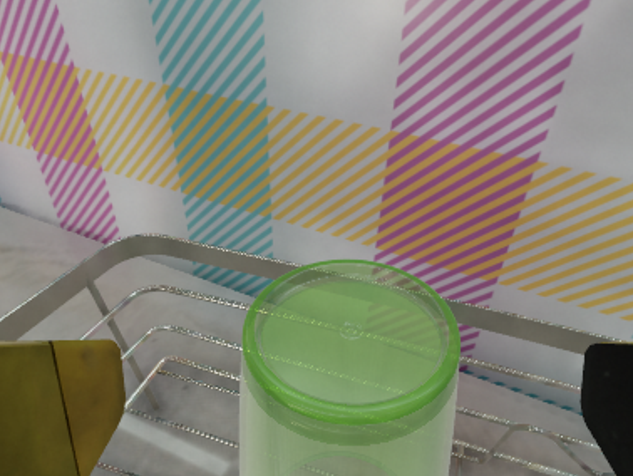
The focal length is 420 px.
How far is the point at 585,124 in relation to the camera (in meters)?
0.208

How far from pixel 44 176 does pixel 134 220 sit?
11.2cm

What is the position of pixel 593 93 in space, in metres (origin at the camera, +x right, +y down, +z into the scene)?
(0.141, -0.072, 0.200)

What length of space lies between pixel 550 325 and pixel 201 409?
0.219m

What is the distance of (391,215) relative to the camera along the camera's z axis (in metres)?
0.288

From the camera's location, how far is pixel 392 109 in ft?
0.827

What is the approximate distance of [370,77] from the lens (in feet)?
0.817

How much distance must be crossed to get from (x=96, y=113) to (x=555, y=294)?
1.243 feet

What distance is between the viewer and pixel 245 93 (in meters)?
0.295

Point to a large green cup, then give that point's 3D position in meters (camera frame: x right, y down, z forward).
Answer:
(310, 408), at (0.000, 0.037, 0.092)

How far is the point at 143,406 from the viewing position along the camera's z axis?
0.286 m

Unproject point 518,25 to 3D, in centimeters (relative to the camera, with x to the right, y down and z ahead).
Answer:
(10.2, -10.4, 20.2)

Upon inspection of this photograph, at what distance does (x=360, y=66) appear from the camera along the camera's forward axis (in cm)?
24.9

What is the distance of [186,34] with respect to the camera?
0.964 feet
